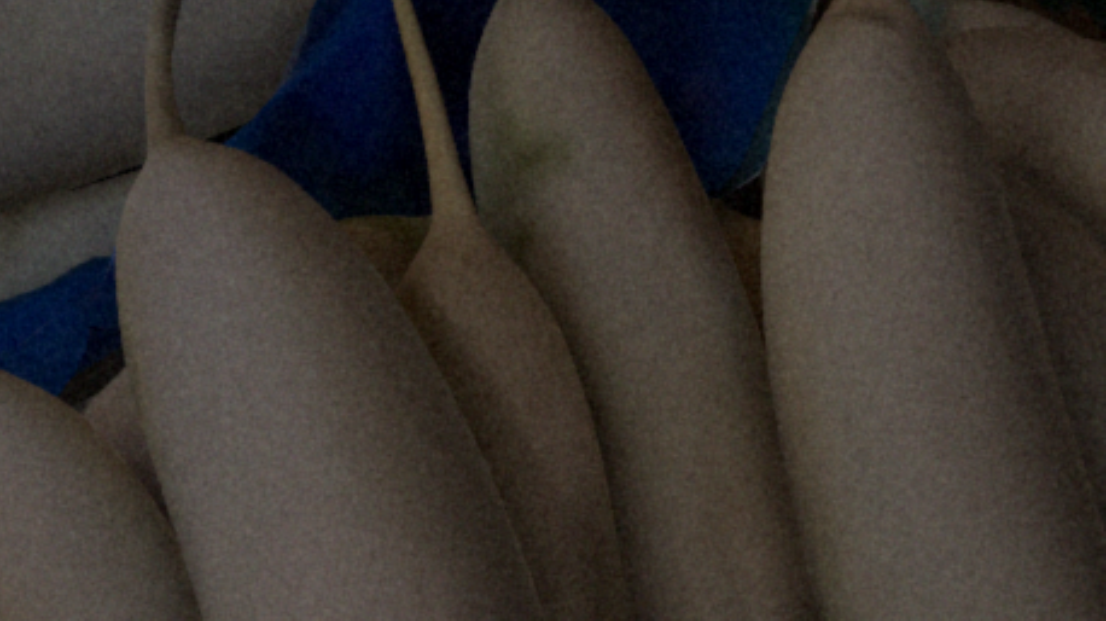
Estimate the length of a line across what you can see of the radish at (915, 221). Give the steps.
Physical span: about 5.9 cm
Edges: (760, 257), (1004, 201)
Span in the image = sqrt((1004 - 760)^2 + (257 - 201)^2) = 250 px
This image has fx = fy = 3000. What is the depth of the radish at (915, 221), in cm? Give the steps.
Depth = focal length * physical span / span in the image = 3000 * 5.9 / 250 = 70.8 cm
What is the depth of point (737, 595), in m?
0.677
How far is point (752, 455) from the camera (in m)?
0.701
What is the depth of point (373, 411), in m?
0.621
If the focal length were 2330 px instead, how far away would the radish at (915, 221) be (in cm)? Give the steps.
Depth = focal length * physical span / span in the image = 2330 * 5.9 / 250 = 55.0 cm
